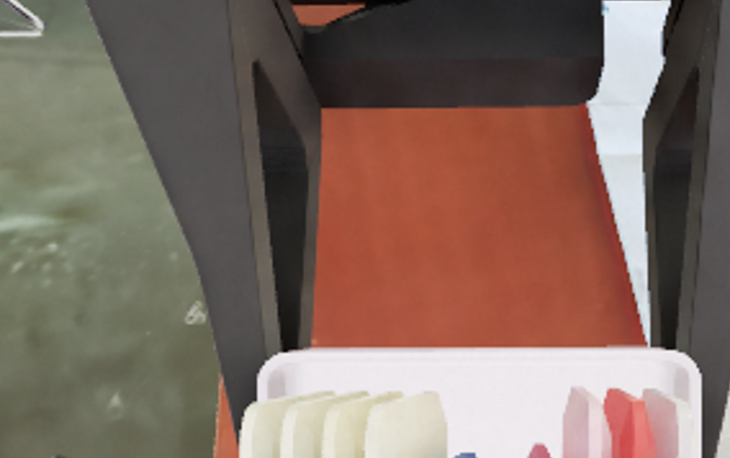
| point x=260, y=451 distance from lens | 10 centimetres |
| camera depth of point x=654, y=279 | 15 centimetres |
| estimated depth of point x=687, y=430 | 10 centimetres |
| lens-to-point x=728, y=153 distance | 11 centimetres |
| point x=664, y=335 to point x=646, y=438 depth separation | 4 centimetres |
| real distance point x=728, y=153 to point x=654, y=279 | 4 centimetres |
